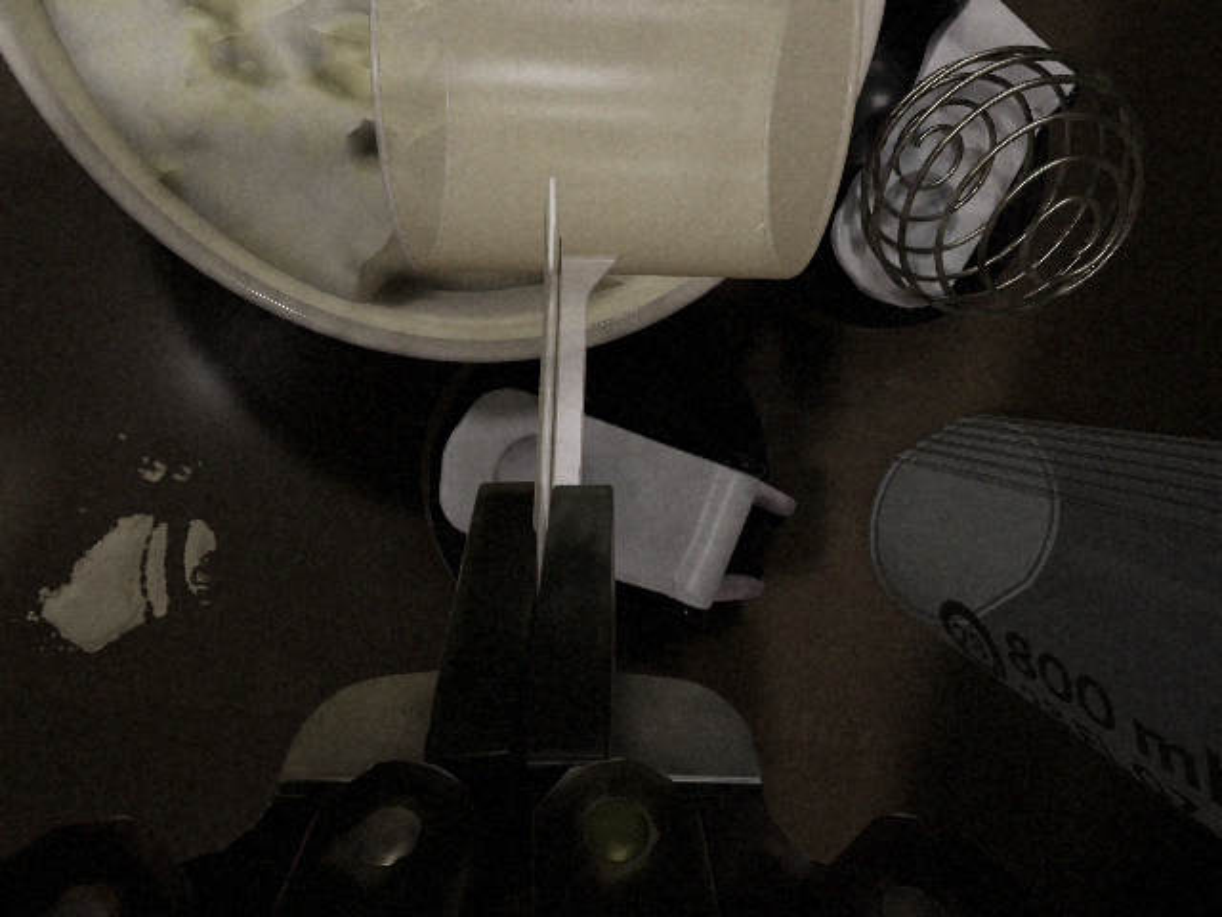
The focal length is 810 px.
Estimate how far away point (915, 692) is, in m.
0.28
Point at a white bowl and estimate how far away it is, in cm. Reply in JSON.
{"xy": [35, 69], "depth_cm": 13.0}
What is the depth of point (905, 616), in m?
0.27
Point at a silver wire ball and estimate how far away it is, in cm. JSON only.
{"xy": [1123, 106], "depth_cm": 14.9}
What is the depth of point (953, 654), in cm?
27.6
